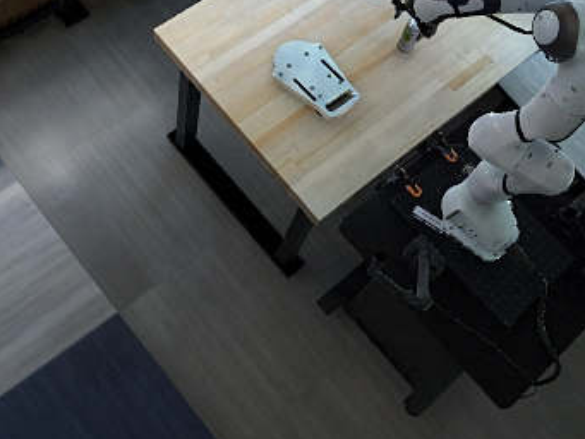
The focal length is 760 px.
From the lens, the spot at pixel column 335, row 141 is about 2.18 m away.
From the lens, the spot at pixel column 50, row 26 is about 2.99 m away.
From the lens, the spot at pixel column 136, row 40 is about 3.03 m away.
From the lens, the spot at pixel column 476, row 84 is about 2.33 m away.
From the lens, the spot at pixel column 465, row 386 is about 2.75 m away.
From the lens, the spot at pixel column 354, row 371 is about 2.70 m away.
